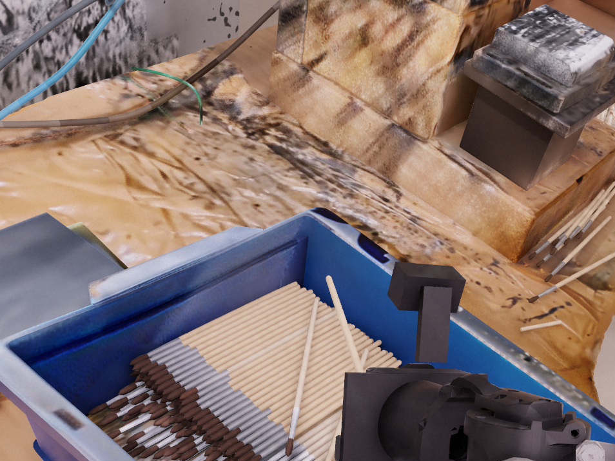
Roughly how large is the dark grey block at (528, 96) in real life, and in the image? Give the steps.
Actual span ≈ 20.7 cm
Endpoints: (476, 157), (590, 26)
Span in the image = √((590 - 476)² + (157 - 26)²) = 174 px
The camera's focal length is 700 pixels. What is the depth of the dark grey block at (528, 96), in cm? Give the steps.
Distance = focal length × actual span / span in the image = 700 × 20.7 / 174 = 83.3 cm
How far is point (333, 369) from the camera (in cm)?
67.7
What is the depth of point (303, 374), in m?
0.66
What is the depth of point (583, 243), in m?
0.98
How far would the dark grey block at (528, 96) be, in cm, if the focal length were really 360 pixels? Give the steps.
Distance = focal length × actual span / span in the image = 360 × 20.7 / 174 = 42.8 cm
